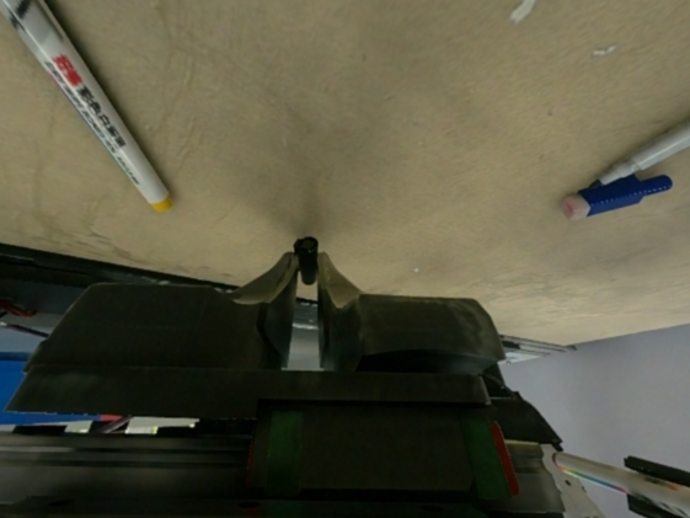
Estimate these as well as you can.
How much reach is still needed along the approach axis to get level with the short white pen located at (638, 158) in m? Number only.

0.02

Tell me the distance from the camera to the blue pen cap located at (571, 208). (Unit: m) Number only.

0.13

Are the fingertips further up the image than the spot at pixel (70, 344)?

yes

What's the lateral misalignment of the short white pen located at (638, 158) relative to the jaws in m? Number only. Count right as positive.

0.16

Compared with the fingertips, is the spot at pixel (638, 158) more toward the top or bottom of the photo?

top

